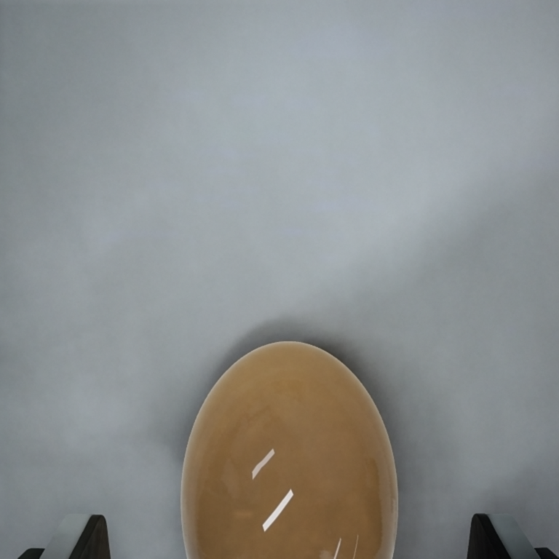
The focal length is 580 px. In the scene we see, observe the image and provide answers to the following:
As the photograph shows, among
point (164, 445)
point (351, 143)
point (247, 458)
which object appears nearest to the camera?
point (247, 458)

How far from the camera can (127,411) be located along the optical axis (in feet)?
0.459

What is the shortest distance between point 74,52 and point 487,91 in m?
0.083

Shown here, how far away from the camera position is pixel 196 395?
13.8 cm

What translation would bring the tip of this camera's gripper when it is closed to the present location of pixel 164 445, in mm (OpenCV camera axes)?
(-30, -9, 23)

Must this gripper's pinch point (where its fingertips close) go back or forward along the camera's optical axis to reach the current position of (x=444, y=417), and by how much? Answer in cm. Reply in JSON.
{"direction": "forward", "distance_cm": 2.0}

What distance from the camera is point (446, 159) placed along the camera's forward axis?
4.79 inches

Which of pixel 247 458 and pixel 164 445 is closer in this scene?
pixel 247 458

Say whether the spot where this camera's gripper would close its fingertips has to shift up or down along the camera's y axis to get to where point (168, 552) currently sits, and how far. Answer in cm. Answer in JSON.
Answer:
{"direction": "down", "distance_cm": 2.2}

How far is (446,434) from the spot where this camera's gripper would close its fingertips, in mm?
46

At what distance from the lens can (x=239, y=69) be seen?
11.6 centimetres

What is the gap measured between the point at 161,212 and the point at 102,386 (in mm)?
45

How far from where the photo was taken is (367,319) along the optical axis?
0.435 ft

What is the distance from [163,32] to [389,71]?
46mm

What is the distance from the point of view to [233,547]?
0.101 meters

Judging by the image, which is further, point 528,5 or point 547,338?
point 547,338

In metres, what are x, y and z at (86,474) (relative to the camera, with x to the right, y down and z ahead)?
(-0.048, 0.049, 0.145)

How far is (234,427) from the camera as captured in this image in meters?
0.103

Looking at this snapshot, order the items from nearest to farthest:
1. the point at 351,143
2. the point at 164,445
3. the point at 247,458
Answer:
1. the point at 247,458
2. the point at 351,143
3. the point at 164,445

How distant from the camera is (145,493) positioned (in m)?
0.147

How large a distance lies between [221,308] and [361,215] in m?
0.038

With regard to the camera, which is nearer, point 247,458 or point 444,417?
point 247,458

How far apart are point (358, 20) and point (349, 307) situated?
0.060m

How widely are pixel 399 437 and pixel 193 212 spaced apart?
0.241 ft

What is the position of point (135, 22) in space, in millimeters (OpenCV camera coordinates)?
(-28, -51, 114)

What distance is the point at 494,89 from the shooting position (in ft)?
0.385

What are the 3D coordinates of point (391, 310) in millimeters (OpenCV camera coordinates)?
(26, 7, 132)
